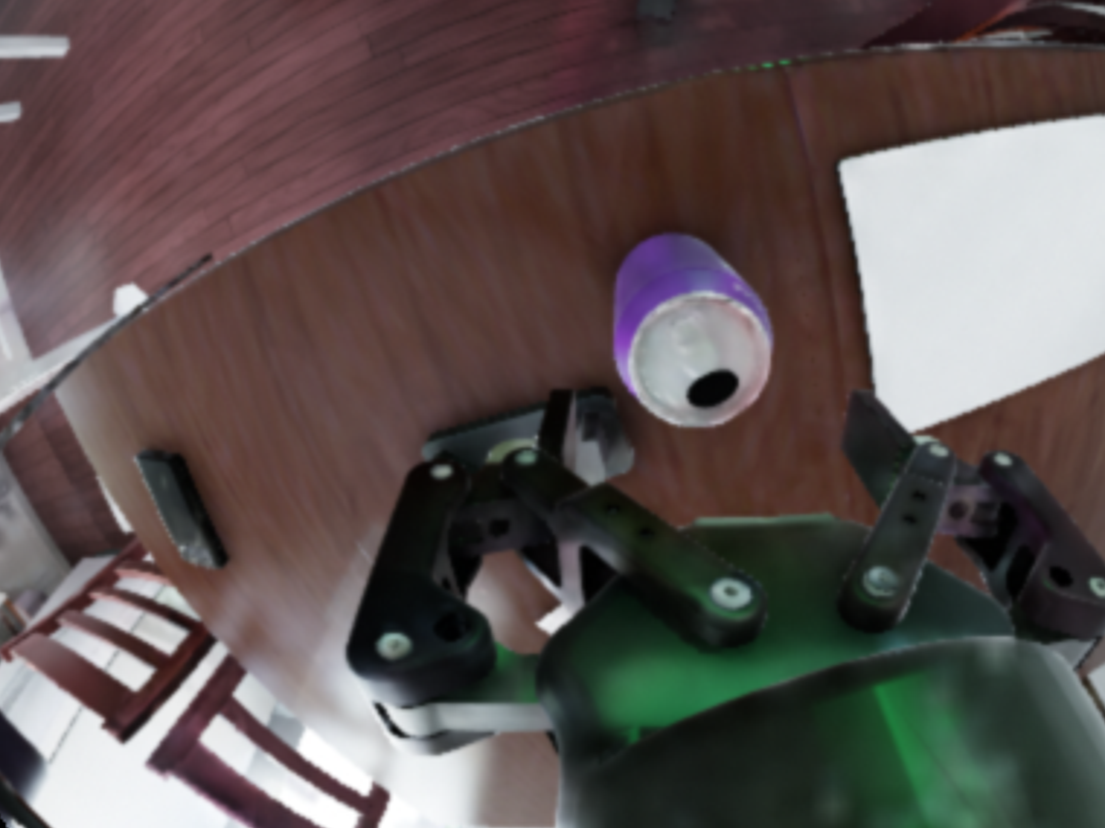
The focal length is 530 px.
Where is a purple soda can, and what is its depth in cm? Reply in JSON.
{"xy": [696, 323], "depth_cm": 19.3}
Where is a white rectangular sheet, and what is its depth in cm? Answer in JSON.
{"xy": [963, 257], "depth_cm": 29.2}
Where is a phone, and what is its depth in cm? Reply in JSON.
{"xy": [181, 521], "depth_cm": 37.3}
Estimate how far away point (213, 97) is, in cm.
86.5
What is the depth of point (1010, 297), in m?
0.302
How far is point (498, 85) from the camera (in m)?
0.911
